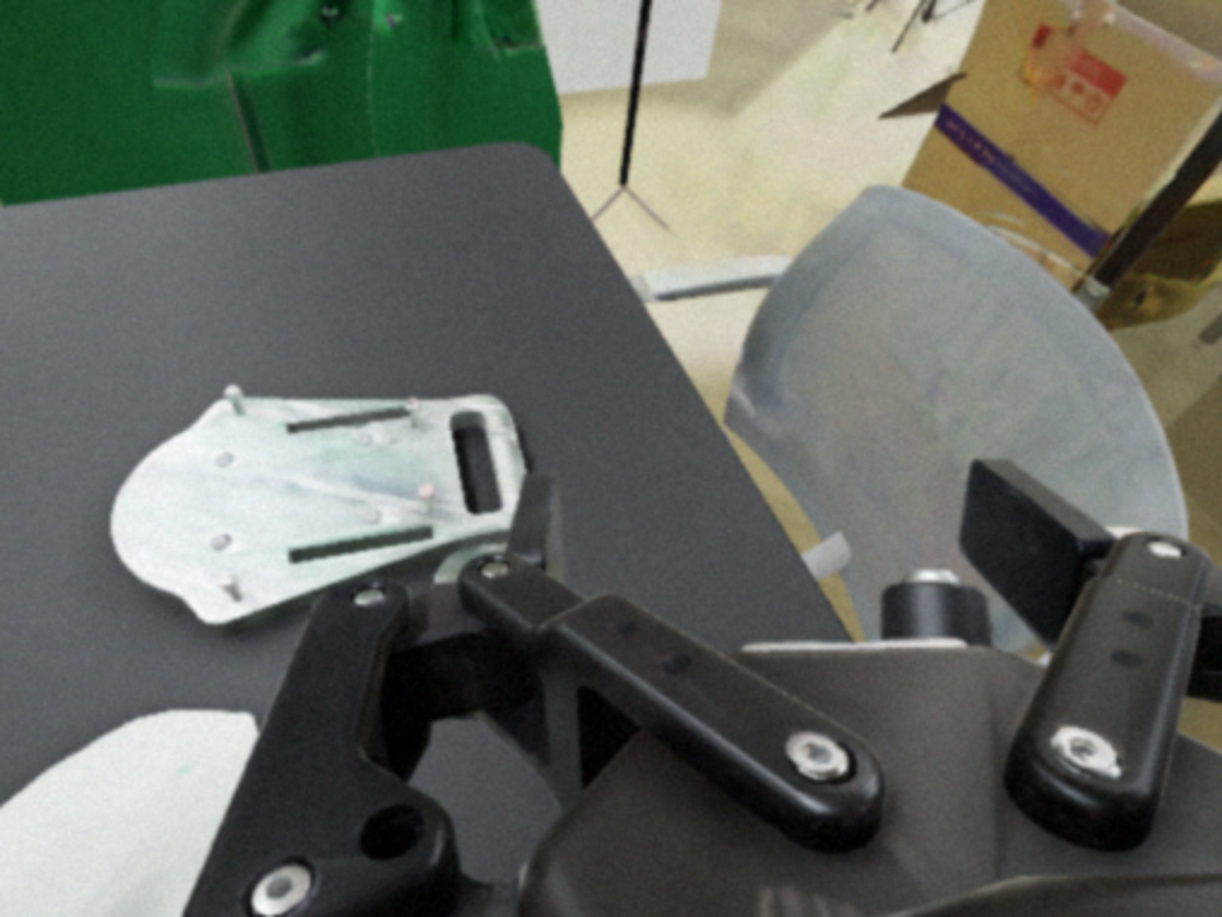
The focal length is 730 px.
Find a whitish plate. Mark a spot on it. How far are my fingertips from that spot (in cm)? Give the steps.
Where the fingertips would meet: pixel (748, 482), depth: about 17.0 cm
Whitish plate: pixel (241, 499), depth: about 51.0 cm
Forward = object depth - fingertip depth = 51.0 - 17.0 = 34.0 cm
Right of the fingertips: about -27.4 cm
Down from the fingertips: about 2.6 cm
Straight-line distance = sqrt(forward^2 + right^2 + down^2) = sqrt(34.0^2 + (-27.4)^2 + 2.6^2) = 43.7 cm
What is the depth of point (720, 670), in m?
0.082
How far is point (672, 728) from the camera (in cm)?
7.8
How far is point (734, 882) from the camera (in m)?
0.065
